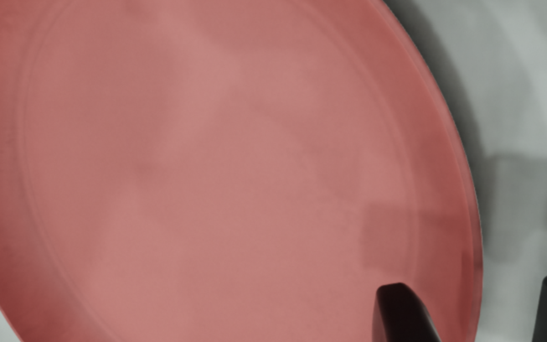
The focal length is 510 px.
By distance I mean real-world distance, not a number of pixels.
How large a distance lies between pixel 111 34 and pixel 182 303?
101 millimetres

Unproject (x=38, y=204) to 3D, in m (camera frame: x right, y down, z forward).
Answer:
(-0.100, 0.014, 0.215)

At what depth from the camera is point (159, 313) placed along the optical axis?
202 mm

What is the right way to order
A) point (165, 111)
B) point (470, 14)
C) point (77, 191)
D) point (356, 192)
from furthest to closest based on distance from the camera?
point (77, 191)
point (165, 111)
point (356, 192)
point (470, 14)

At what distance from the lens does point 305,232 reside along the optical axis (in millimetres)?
158

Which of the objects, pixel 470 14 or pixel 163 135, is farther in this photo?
pixel 163 135

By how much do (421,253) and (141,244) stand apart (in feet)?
0.35

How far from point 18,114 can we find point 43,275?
0.232ft

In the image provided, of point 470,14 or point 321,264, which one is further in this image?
point 321,264

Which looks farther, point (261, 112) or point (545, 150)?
point (261, 112)

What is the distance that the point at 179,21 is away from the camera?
15.5 cm

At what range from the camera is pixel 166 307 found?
0.651 feet

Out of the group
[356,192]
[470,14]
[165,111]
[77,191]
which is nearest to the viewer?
[470,14]

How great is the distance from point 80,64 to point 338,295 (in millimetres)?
120

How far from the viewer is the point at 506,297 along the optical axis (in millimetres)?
141

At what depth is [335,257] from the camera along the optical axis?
0.16 meters

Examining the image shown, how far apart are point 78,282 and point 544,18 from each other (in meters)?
0.20

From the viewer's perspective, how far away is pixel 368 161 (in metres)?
0.14

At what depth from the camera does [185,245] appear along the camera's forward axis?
18.4 centimetres

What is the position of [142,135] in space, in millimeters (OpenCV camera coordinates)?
(-46, -13, 177)

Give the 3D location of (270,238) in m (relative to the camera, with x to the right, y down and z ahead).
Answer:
(-0.001, 0.022, 0.165)

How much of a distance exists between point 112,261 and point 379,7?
15.0 centimetres

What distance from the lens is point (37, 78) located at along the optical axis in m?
0.19
